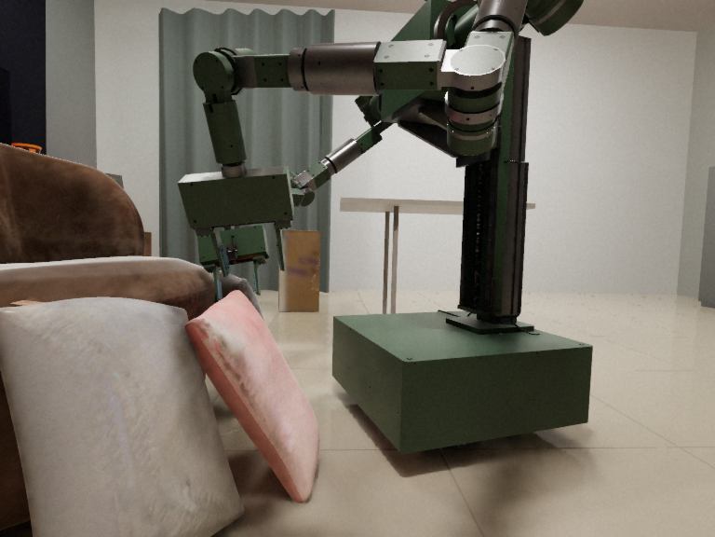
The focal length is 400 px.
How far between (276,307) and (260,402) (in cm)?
219.8

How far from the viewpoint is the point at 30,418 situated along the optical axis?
49.2 centimetres

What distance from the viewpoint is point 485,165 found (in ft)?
3.701

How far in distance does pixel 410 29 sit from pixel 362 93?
62.6cm

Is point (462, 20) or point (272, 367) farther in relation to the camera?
point (462, 20)

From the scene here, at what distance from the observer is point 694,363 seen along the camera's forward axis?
1.730 meters

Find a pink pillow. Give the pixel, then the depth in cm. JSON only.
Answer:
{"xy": [268, 400], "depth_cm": 74.4}

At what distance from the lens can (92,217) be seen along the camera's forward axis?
3.920 feet

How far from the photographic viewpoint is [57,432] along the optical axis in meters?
0.494

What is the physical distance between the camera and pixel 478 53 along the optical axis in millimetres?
461

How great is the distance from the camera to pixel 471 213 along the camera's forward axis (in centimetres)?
118.8

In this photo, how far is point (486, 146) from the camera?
0.522m

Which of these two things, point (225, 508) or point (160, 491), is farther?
point (225, 508)

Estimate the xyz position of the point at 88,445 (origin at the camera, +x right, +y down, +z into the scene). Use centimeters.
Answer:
(-33.5, 22.0, 50.4)

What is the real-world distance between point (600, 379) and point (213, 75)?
5.178 feet

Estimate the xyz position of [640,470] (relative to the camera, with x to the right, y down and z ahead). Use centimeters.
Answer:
(61.4, 43.8, 87.8)

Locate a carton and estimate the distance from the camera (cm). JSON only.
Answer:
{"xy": [304, 272], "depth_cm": 269.9}

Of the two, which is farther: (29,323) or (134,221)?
(134,221)

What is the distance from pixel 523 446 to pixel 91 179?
1.404 m
